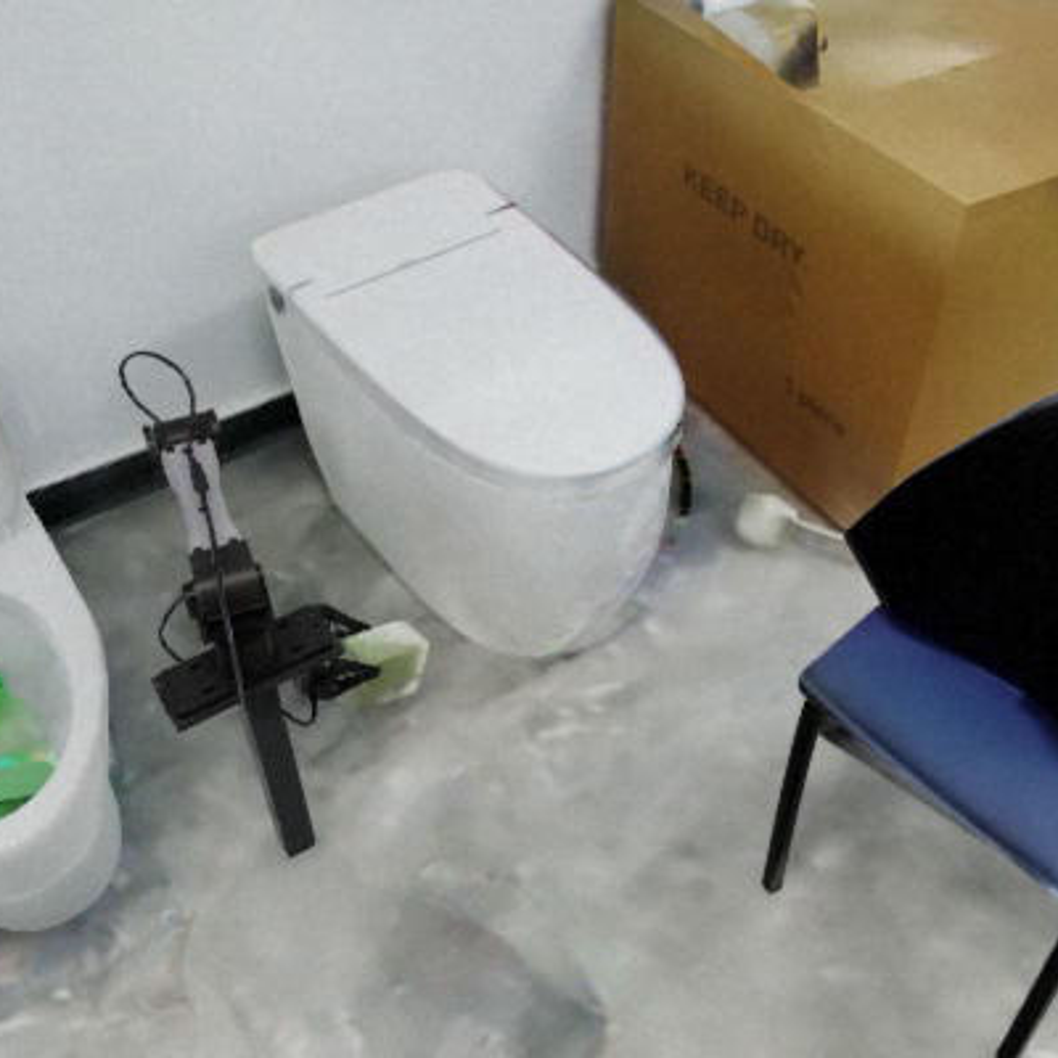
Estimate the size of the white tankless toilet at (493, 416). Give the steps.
Actual size ≈ 74.3 cm
Opposite edges: (296, 219), (645, 568)
Apparent size = √((645 − 296)² + (568 − 219)²) = 494 px
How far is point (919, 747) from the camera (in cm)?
137.3
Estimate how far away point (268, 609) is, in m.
1.41
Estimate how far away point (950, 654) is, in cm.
145.6
